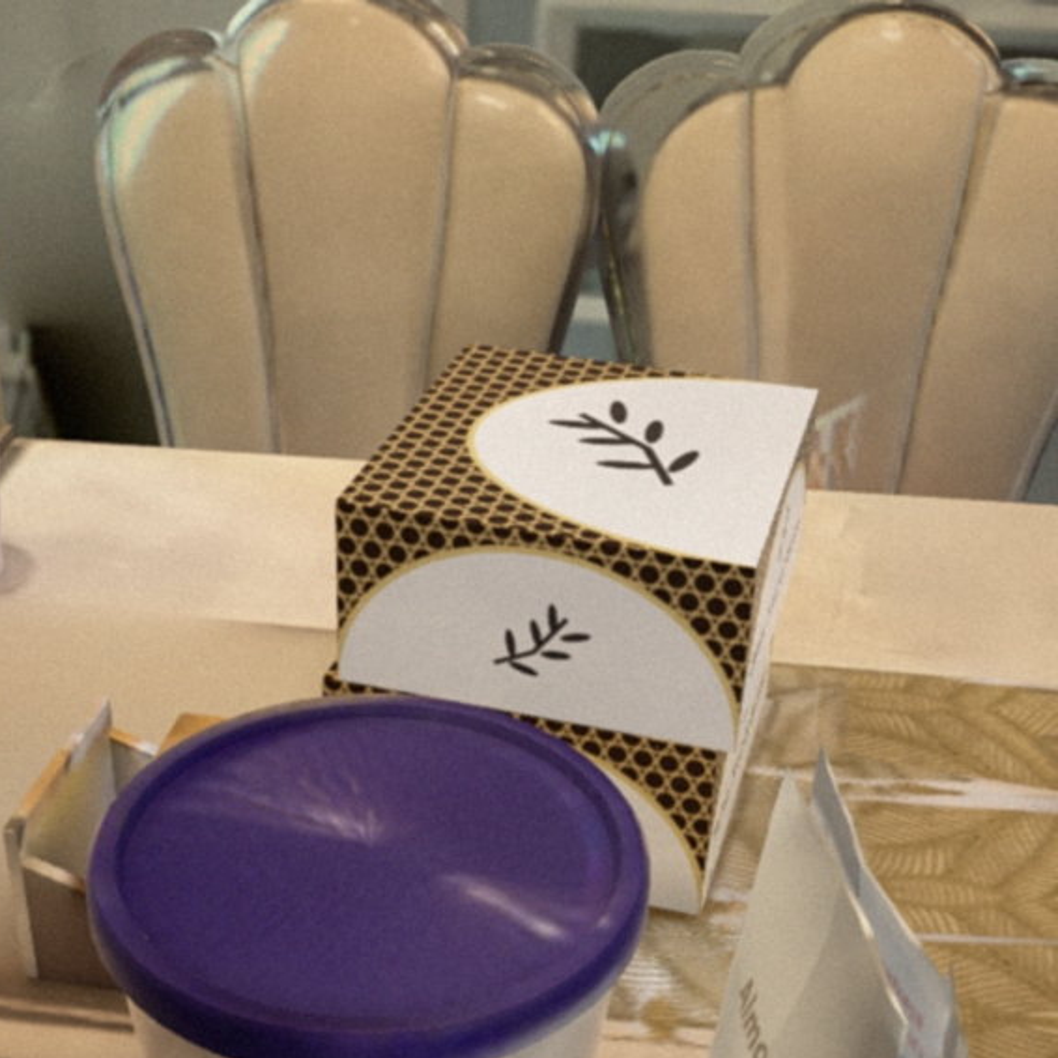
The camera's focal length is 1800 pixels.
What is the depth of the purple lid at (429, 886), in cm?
65.3
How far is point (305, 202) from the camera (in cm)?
159.5
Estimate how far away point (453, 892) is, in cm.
65.8
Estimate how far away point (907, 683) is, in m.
1.135
